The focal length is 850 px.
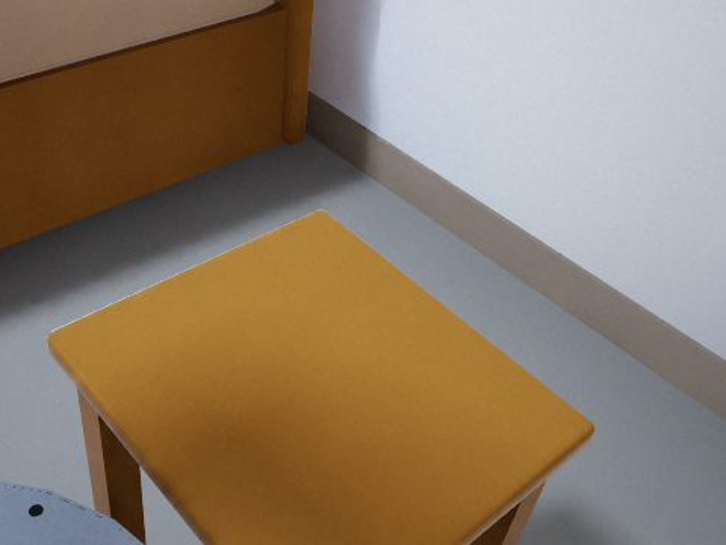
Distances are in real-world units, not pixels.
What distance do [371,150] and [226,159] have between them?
0.984ft

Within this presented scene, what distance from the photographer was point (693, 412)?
1.39 metres

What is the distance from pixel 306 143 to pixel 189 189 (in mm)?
300

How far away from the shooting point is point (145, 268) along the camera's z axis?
1.48 meters

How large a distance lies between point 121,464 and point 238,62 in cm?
90.6

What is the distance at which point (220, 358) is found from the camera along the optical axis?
68.6 centimetres

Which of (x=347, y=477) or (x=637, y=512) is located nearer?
(x=347, y=477)

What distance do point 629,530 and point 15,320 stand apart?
983 mm

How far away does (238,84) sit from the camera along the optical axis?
152.8 cm

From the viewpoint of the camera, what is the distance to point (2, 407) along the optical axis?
1222 mm

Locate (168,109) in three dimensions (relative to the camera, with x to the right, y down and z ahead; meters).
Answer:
(-0.334, -0.280, 1.457)

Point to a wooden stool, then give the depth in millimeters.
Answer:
[241,436], 632 millimeters

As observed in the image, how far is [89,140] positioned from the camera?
4.542ft

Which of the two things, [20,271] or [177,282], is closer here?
[177,282]

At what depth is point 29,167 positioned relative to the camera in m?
1.34

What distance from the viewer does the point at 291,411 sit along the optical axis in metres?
0.66

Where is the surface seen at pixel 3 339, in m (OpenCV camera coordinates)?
(-0.562, 0.105, 1.316)

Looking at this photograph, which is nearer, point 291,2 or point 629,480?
point 629,480
